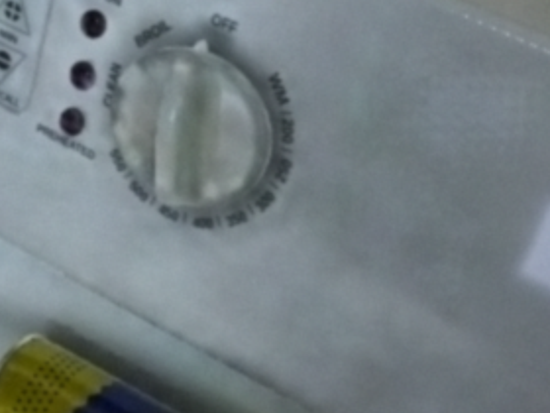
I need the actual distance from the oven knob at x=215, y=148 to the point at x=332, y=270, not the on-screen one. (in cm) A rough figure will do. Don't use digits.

Six centimetres.

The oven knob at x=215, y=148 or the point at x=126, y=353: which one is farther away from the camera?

The point at x=126, y=353.

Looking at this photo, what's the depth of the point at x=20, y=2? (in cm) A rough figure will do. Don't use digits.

Forty centimetres.

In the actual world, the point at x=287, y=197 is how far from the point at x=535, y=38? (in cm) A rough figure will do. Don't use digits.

Nine centimetres.

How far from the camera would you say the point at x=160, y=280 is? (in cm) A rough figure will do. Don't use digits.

Forty-one centimetres.

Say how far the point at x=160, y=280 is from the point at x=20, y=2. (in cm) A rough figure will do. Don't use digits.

Eleven centimetres.

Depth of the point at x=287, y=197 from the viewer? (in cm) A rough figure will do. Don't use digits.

Thirty-eight centimetres.

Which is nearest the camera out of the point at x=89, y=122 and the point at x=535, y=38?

The point at x=535, y=38.

